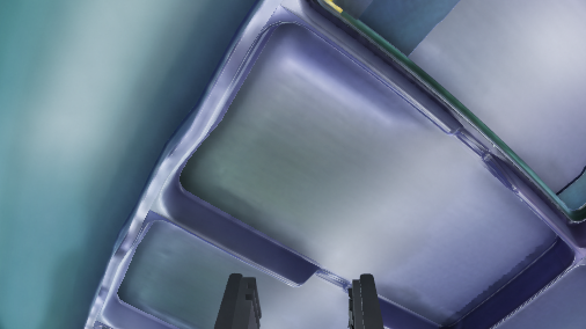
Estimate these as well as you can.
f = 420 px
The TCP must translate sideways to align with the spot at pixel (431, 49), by 0.045 meters to the right.
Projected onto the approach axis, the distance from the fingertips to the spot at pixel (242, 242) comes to 0.056 meters.
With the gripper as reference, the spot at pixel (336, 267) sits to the right.
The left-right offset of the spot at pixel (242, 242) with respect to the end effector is 0.029 meters to the left.
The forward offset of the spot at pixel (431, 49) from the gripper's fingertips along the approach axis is 0.070 meters.
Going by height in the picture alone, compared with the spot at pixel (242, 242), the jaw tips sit lower.
